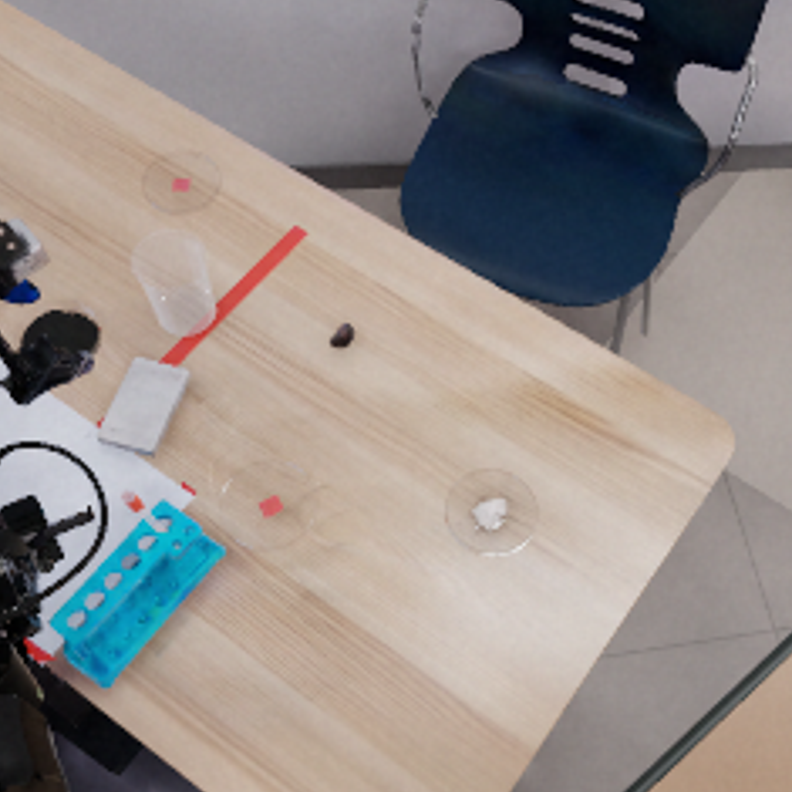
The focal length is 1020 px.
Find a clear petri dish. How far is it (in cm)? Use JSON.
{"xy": [166, 180], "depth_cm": 120.2}
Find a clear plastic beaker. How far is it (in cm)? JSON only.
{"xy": [193, 301], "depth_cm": 105.7}
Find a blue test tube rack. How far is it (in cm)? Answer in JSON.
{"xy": [126, 628], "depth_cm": 94.3}
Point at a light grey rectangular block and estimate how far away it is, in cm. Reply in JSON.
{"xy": [146, 396], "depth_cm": 105.8}
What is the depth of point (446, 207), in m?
1.558
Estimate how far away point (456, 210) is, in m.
1.558
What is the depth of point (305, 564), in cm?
99.1
